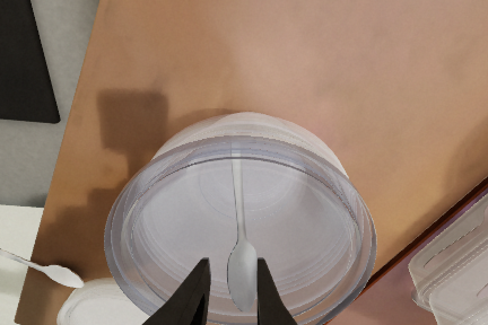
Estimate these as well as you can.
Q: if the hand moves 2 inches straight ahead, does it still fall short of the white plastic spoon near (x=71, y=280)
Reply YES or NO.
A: YES
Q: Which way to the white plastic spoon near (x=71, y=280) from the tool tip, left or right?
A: Left
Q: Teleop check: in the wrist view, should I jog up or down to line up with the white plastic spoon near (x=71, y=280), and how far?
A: Down: 4.9 inches
